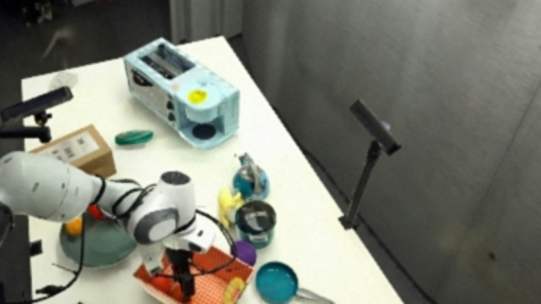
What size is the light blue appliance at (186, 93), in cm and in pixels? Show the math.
True size ≈ 49.5 cm
Edge pixels: (136, 49), (235, 135)
Size in the image = √((235 - 136)² + (135 - 49)²) = 131 px
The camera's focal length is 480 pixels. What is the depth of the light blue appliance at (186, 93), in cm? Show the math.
Depth = focal length × true size / size in the image = 480 × 49.5 / 131 = 181.4 cm
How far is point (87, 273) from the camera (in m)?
1.326
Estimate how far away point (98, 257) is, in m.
1.355
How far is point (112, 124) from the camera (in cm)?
179.4
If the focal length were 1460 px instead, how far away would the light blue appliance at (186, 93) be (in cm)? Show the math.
Depth = focal length × true size / size in the image = 1460 × 49.5 / 131 = 551.7 cm
